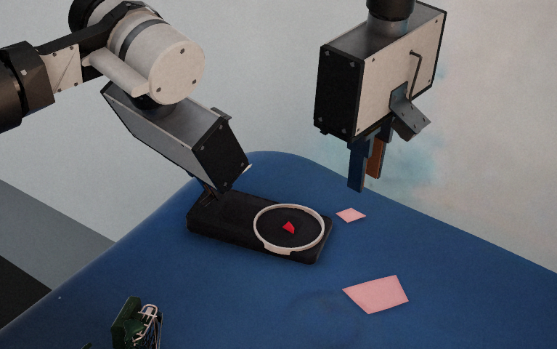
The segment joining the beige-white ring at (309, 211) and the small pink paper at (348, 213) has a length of 5cm.
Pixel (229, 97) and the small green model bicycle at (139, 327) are 90cm apart.
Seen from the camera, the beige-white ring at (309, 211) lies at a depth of 98cm.
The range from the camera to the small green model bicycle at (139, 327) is 72cm.
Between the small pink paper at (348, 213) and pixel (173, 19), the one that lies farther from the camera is pixel (173, 19).
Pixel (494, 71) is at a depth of 123cm.
